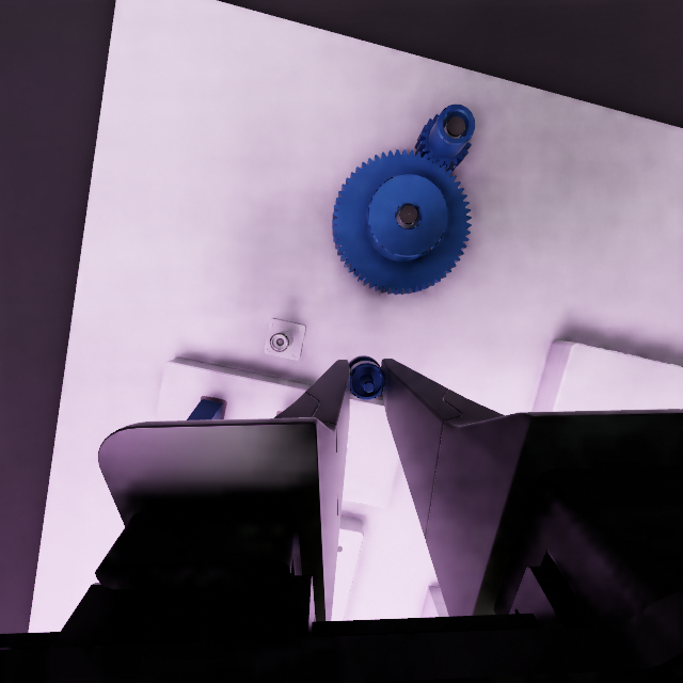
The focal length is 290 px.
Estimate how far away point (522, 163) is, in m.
0.139
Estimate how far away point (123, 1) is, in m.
0.127
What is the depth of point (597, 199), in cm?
14.2
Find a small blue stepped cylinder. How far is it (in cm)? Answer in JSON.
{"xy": [364, 374], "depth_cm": 10.5}
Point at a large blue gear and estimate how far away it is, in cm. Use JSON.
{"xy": [383, 253], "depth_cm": 12.7}
